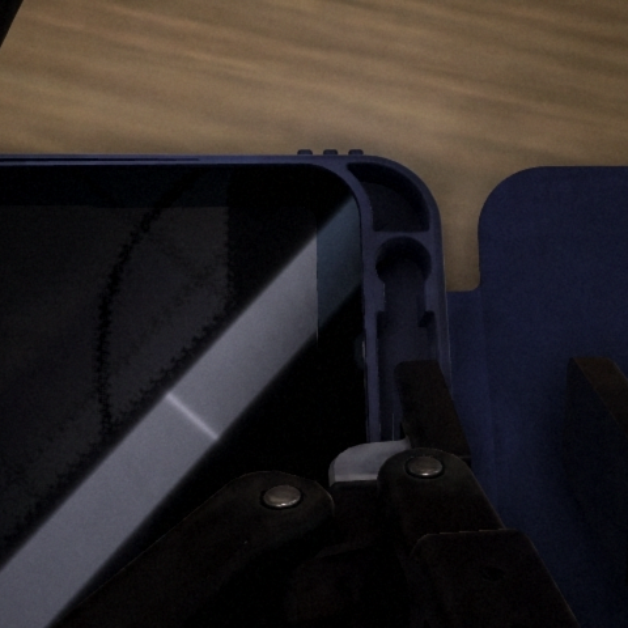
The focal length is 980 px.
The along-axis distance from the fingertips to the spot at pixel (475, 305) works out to 0.9 inches.
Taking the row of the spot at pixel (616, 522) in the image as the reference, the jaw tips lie above it.
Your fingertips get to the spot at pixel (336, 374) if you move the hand 1.1 inches to the left, 0.2 inches up and 0.3 inches forward.
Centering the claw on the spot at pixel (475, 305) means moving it 0.1 inches to the left and 0.5 inches up.
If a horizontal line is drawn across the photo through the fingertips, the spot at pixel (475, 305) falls above it.
